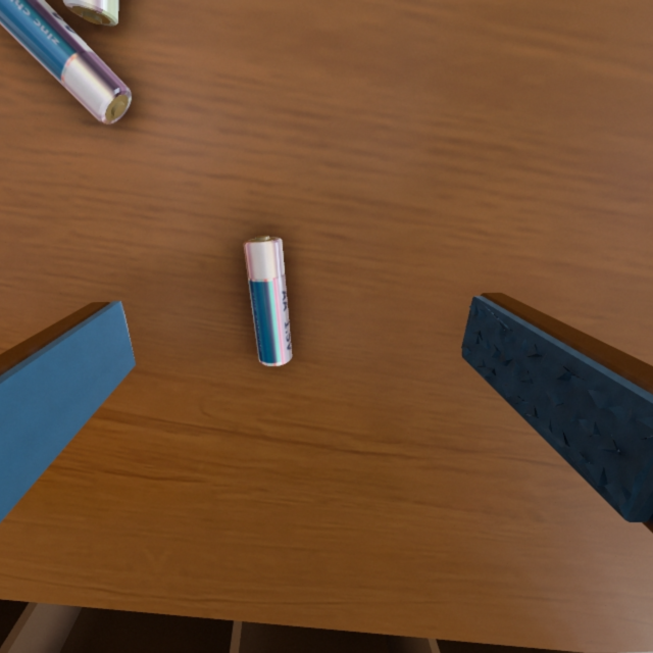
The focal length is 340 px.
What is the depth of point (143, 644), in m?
1.20
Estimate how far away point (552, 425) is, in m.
0.06
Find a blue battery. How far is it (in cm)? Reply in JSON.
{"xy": [259, 265], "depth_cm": 11.9}
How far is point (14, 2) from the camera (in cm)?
9.3
